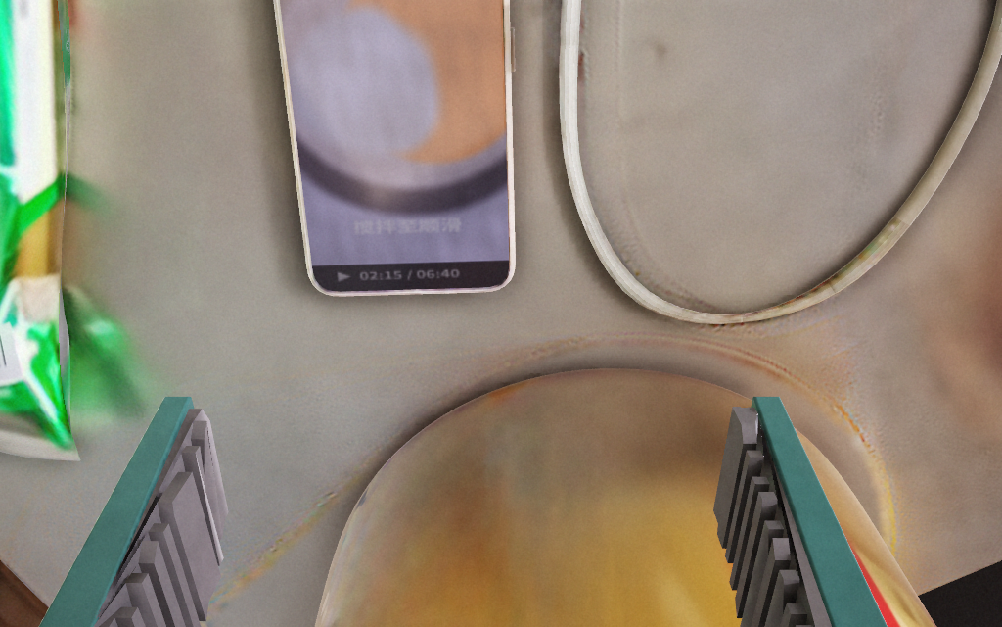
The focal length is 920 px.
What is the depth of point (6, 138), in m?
0.300
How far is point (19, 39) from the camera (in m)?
0.289
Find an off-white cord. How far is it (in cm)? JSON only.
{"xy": [912, 209], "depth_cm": 33.4}
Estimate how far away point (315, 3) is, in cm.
29.9
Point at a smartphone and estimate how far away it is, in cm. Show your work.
Location: (374, 114)
Endpoints: (291, 148), (512, 147)
Apparent size = √((512 - 291)² + (148 - 147)²) = 221 px
Physical size ≈ 7.7 cm
Depth = focal length × physical size / apparent size = 920 × 7.7 / 221 = 32.1 cm
